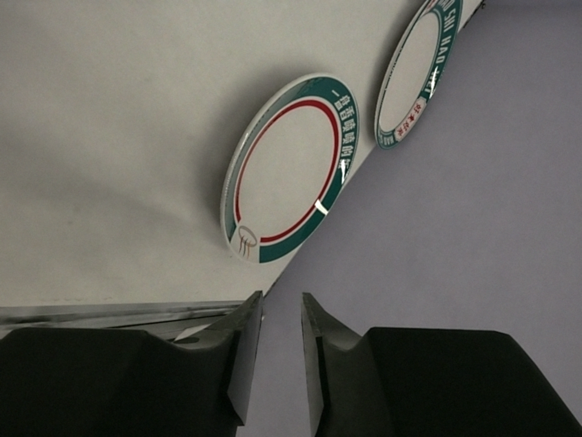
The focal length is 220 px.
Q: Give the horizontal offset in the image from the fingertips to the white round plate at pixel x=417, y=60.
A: I'd say 7.7 inches right.
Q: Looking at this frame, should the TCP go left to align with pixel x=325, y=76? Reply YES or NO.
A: NO
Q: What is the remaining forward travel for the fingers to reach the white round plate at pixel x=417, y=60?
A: 12.5 inches more.
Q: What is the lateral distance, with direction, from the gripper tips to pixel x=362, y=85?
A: Maybe 3.8 inches right.
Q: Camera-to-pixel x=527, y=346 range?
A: It's roughly 10.9 inches from the lens.
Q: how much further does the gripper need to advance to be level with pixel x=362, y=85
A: 9.1 inches more.
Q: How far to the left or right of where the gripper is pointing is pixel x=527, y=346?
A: Looks like 11.9 inches right.
